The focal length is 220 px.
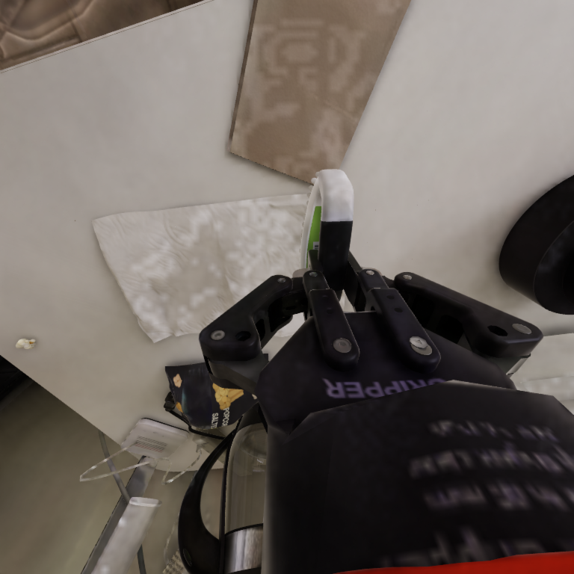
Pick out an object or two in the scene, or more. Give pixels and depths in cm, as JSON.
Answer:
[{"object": "black power cord", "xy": [170, 400], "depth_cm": 39.8}]

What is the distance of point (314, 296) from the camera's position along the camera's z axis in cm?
9.7

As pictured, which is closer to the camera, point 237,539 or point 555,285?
point 555,285

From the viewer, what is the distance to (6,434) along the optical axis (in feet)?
2.836

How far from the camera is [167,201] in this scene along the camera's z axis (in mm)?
233

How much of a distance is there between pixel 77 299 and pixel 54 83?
24.2cm

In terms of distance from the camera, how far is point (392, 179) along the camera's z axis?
22.0 centimetres

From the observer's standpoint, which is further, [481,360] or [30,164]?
[30,164]

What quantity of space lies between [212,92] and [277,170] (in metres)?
0.081

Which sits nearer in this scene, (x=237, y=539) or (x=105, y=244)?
(x=105, y=244)

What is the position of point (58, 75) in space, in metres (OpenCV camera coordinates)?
(-0.191, -0.176, 0.181)

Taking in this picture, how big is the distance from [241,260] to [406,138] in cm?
20.7

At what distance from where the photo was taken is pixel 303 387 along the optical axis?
2.60 inches

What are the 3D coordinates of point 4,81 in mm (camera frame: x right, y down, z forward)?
(-238, -173, 183)

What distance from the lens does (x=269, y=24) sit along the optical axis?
0.162m

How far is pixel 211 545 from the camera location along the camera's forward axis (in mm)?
299

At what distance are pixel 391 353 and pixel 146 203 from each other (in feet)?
0.889

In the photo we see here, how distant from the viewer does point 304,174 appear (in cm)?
21.5
